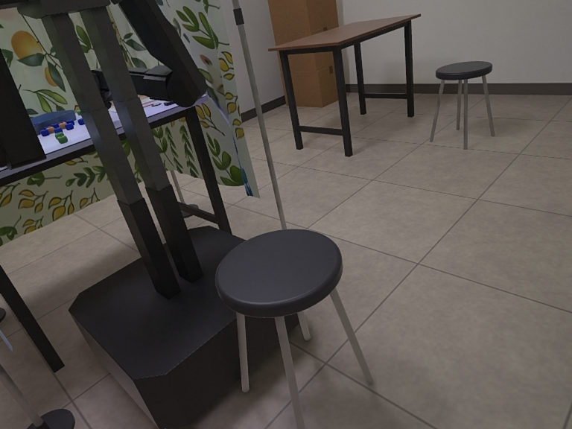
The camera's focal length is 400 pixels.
How far from the camera would you say the stool seen at (302,274) is, in metres?
Approximately 0.93 m
Please tell me whether point (466,214) or point (550,252) is farther from the camera.
Point (466,214)
From the camera's viewpoint, is point (111,56) closer in than point (380,361)? Answer yes or no.
Yes
what's the real distance point (111,56) to the stool seen at (302,274)
Report lengths in metres.
Approximately 0.73 m
